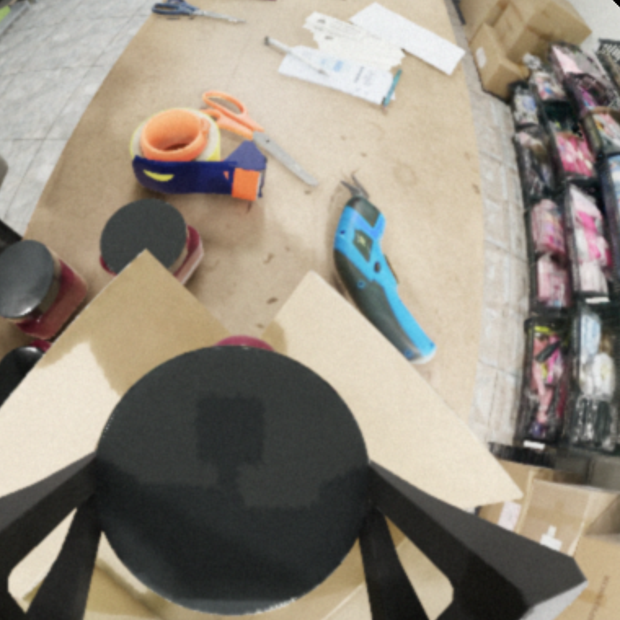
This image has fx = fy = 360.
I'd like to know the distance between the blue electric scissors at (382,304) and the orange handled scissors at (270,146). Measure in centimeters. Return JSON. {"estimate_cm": 24.0}
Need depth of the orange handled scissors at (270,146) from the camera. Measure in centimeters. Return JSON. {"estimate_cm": 43.0}
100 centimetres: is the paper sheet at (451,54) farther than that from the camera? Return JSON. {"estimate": false}
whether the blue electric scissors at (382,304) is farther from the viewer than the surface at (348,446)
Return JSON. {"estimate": true}
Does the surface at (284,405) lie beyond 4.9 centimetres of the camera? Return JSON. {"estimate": true}
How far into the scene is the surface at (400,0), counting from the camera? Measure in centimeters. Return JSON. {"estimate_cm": 63.0}
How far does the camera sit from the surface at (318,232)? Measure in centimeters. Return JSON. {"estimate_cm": 41.9}
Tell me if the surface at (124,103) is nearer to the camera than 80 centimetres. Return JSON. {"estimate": true}
